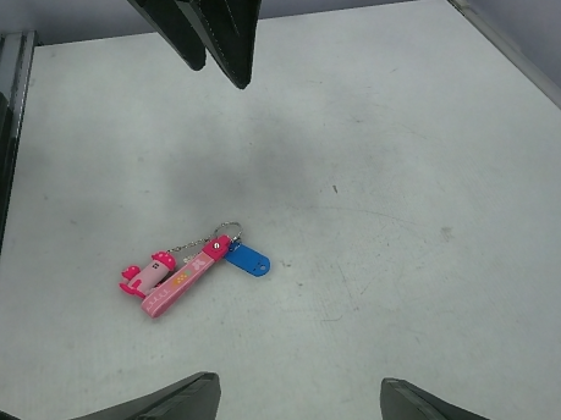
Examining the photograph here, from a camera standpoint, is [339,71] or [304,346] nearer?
[304,346]

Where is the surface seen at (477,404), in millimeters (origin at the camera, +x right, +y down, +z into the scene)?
(160, 159, 280)

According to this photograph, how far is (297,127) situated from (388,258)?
0.217 meters

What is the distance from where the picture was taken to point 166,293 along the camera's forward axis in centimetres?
33.7

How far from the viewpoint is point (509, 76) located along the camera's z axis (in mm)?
562

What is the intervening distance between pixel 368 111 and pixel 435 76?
0.140 metres

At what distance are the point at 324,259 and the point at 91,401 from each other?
232 mm

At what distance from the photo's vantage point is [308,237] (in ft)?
1.268

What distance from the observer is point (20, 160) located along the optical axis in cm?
46.3

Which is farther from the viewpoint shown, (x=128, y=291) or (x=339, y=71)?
(x=339, y=71)

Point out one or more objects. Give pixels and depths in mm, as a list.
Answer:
- keyring (179, 285): 343 mm

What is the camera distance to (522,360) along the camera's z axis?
0.301m

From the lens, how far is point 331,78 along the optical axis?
561 mm

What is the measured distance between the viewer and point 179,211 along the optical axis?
41.1cm

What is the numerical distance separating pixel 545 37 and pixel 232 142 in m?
0.511

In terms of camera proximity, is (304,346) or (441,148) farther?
(441,148)

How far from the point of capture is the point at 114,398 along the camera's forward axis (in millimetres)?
294

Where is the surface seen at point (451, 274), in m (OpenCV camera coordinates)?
(0.170, 0.064, 0.355)
